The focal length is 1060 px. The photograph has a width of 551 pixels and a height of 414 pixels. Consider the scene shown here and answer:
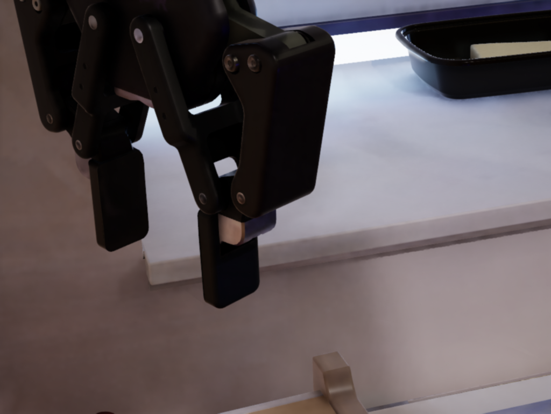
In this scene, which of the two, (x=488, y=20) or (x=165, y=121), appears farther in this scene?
(x=488, y=20)

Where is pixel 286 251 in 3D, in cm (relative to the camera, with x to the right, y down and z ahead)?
(0.8, 3.2, 76.5)

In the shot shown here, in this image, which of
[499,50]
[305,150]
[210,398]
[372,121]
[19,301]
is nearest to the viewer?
[305,150]

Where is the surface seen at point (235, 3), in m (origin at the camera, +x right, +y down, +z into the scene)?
(-0.012, -0.064, 0.334)

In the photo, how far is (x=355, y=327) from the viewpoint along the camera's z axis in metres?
0.83

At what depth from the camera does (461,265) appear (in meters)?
0.83

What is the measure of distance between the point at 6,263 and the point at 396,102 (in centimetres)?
44.8

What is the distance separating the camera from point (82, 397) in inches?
30.92

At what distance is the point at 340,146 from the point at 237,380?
0.764 ft

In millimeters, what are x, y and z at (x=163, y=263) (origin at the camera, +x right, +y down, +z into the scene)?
(-78, 40, 742)

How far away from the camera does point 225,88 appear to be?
0.36 m

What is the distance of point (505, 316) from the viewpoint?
0.86 meters

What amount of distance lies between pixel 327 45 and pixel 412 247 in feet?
1.66

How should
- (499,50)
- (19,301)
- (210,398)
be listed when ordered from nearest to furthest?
(19,301) → (210,398) → (499,50)

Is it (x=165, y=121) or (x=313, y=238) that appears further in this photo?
(x=313, y=238)

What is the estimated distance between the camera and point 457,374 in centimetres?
87.3

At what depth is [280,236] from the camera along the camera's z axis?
0.77 meters

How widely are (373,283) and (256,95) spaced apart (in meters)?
0.52

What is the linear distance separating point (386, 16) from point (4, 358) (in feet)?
1.95

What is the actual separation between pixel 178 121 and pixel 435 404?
0.58 m

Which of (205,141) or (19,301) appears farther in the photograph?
(19,301)

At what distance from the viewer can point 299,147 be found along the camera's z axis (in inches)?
13.12

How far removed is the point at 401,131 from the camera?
954 mm
